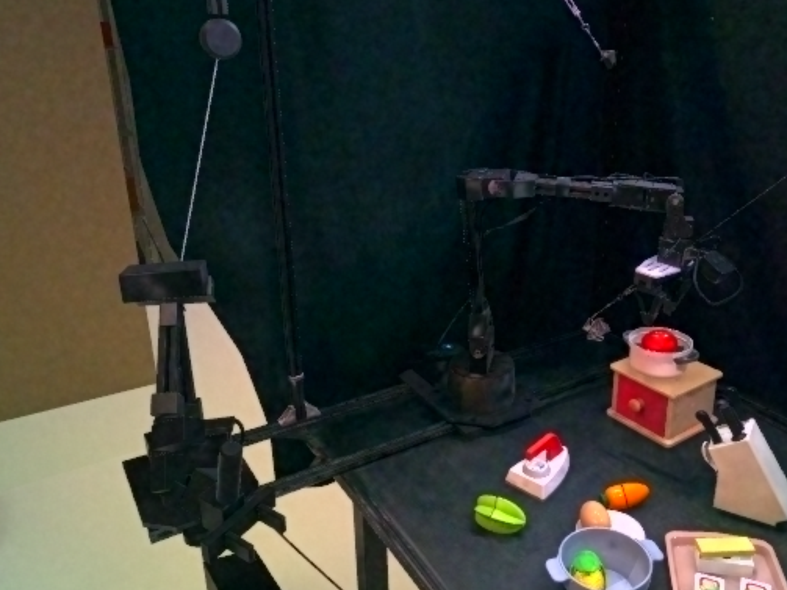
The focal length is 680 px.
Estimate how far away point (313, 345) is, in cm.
124.3
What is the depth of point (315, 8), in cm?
107.9
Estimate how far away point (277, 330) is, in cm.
121.0
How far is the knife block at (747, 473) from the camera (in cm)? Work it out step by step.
Actual size ≈ 10.5 cm
Opposite edges: (716, 477), (781, 470)
Size in the image = √((781 − 716)² + (477 − 470)²) = 65 px
Distance = focal length × actual size / size in the image = 680 × 10.5 / 65 = 109.8 cm
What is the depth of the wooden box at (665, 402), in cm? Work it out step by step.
Actual size ≈ 18.6 cm
Opposite edges: (612, 399), (713, 406)
Size in the image = √((713 − 612)² + (406 − 399)²) = 101 px
Distance = focal length × actual size / size in the image = 680 × 18.6 / 101 = 125.2 cm
